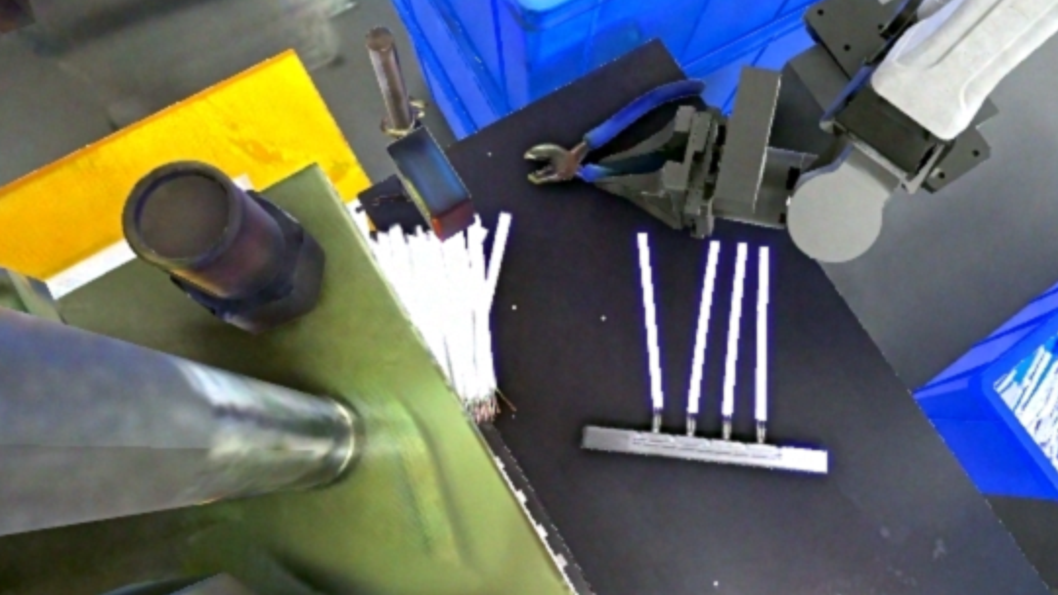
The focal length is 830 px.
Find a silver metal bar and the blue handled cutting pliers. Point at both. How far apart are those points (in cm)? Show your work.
Silver metal bar: at (591, 437), depth ~ 63.0 cm
Blue handled cutting pliers: at (564, 167), depth ~ 67.8 cm
Offset across the image ~ 21.1 cm
Depth offset = 67.8 - 63.0 = 4.8 cm
Distance = sqrt(offset across the image**2 + depth offset**2) = sqrt(21.1**2 + 4.8**2) = 21.6 cm
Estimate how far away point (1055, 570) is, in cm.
85.7
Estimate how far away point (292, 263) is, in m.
0.359
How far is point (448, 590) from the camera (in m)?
0.377
